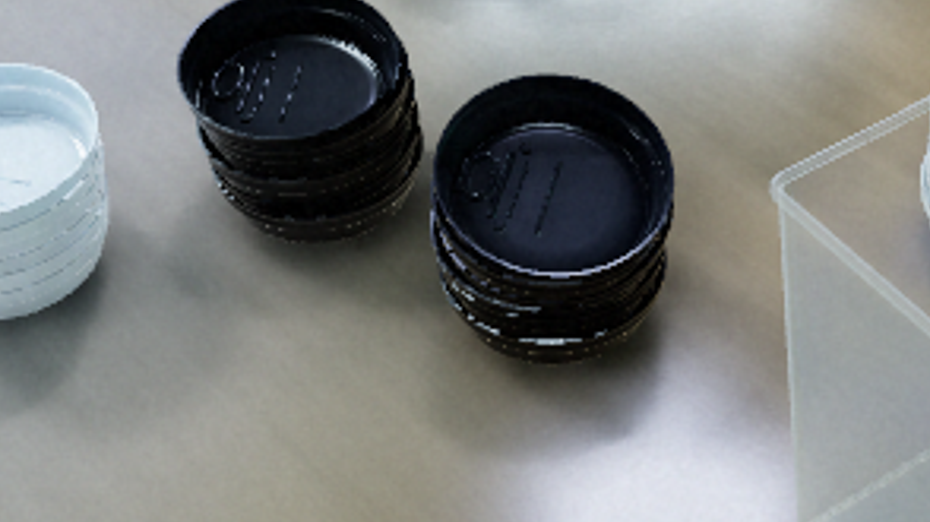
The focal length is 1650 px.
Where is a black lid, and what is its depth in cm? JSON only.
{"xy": [577, 147], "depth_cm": 58.7}
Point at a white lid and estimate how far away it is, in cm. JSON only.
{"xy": [30, 147], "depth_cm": 59.9}
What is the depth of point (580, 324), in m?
0.568
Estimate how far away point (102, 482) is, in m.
0.556
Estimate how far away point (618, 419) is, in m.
0.570
